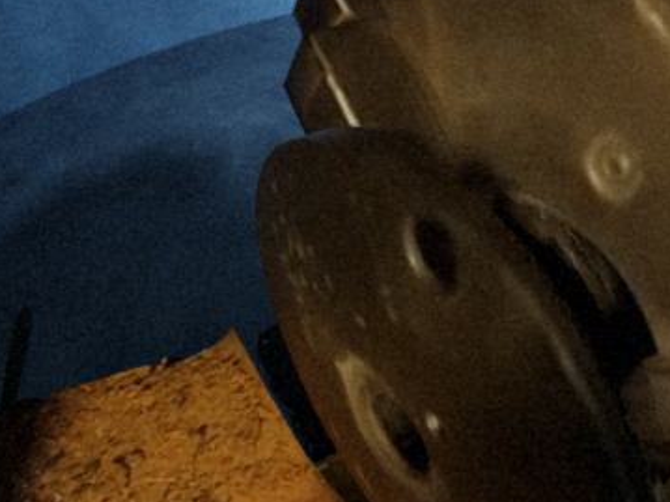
Operator: Has the surface at column 420, row 364 got more than 110 mm of space between it and the camera?
Robot: No.
Operator: camera-to-surface at column 628, row 288 minus camera-to-dark round plate @ column 482, row 351 (millimeters)?
Robot: By about 27 mm.
Operator: From the camera, how far is the surface at column 372, row 217 (millimeters)?
Robot: Looks like 71 mm.
Operator: Compare the surface at column 575, row 183 with the surface at column 650, row 25: which one is closer to the camera?
Robot: The surface at column 650, row 25.
Operator: Less than 200 mm between the lens and the surface at column 609, row 191?
Robot: Yes.
Operator: Depth to the surface at column 340, row 353, please. (in millimeters)
Robot: Somewhere near 112 mm.
